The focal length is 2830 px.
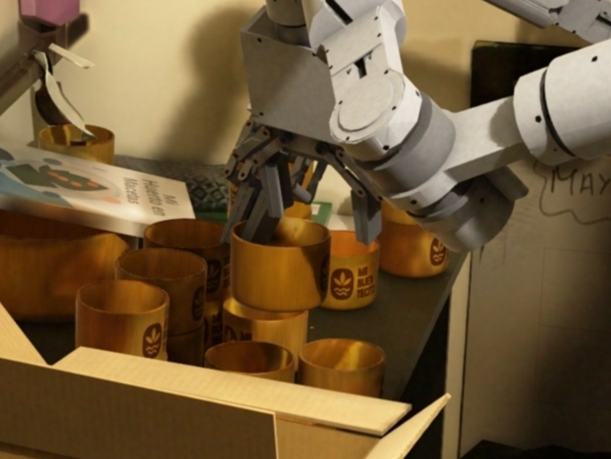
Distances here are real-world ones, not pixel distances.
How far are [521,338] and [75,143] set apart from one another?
21.63 inches

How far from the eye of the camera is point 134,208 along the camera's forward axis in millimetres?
2898

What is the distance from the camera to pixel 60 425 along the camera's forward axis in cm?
201.2

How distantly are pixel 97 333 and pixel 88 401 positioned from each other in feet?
1.958

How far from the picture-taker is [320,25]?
6.681ft

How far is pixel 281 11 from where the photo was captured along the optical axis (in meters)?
2.247

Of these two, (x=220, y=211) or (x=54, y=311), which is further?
(x=220, y=211)

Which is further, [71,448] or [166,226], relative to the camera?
[166,226]

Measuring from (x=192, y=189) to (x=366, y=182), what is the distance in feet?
2.736

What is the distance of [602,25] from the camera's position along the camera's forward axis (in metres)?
2.722

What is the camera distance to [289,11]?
2245mm

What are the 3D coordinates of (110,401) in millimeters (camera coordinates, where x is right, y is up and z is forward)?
(-136, -120, 1977)

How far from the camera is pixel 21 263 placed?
2.831 meters

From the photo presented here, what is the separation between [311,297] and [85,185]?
517 mm

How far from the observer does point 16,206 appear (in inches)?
110.43

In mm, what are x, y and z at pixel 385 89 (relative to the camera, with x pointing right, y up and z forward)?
(55, 97, 1961)

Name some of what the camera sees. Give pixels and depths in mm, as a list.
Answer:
- brown cardboard box (83,442): 2013 mm
- white book (91,192): 2911 mm

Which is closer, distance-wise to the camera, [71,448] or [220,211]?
[71,448]
